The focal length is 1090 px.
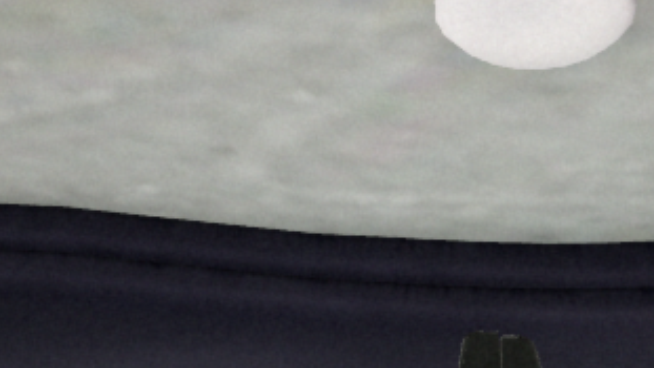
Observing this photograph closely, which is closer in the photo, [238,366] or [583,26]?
[583,26]

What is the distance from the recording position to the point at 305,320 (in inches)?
7.04

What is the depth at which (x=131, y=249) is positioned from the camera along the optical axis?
0.572 ft

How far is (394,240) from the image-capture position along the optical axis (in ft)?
0.58

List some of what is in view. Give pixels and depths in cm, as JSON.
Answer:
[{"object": "small white disc", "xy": [581, 3], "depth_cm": 10.6}]

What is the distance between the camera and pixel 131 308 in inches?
7.03

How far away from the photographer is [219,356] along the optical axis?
0.658 ft

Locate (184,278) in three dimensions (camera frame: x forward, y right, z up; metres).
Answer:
(0.174, -0.022, -0.015)

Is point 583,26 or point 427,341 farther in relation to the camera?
point 427,341

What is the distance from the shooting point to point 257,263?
0.18 meters

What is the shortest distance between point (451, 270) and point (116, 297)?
5.3 cm

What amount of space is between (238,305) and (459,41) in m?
0.08

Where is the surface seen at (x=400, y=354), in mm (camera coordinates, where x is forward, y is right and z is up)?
(192, 13, -30)

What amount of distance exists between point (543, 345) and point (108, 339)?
76mm

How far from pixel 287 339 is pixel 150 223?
1.26 inches

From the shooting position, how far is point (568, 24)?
0.11 meters

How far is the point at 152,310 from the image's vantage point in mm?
179
